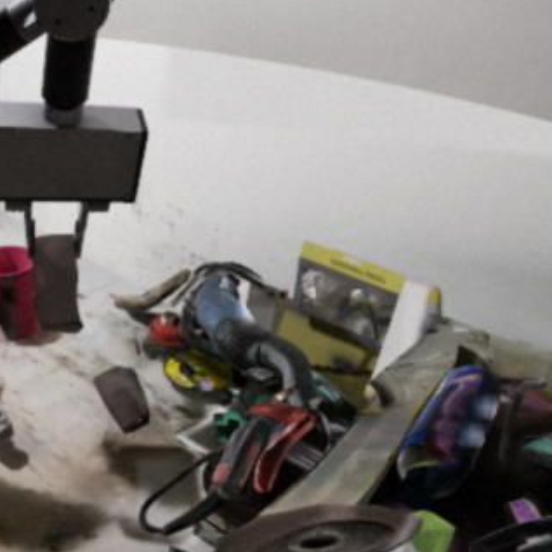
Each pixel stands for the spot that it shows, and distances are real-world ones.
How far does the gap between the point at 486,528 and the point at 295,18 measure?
23.94 inches

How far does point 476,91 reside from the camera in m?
0.55

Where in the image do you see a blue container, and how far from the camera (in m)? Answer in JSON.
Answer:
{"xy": [426, 450], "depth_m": 0.384}

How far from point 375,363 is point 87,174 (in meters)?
0.43

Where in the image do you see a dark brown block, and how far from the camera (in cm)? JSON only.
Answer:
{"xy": [51, 301], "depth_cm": 51.0}

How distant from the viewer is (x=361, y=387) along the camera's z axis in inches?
27.57

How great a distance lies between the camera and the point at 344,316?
0.68 meters

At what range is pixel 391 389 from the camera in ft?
1.60

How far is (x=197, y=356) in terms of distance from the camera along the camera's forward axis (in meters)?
0.73

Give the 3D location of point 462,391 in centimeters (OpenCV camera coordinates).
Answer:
(16.4, 10.5, 44.7)

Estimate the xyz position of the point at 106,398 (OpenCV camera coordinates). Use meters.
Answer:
(-0.208, 0.157, 0.631)

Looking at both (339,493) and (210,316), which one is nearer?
(339,493)

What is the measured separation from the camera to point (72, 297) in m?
0.52

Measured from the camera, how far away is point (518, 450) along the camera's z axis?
0.46 m

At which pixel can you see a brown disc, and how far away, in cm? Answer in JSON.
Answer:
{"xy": [349, 530], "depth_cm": 32.2}

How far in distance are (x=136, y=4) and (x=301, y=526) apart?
30.38 inches

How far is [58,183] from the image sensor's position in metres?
0.45

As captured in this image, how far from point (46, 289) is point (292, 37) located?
1.423 ft
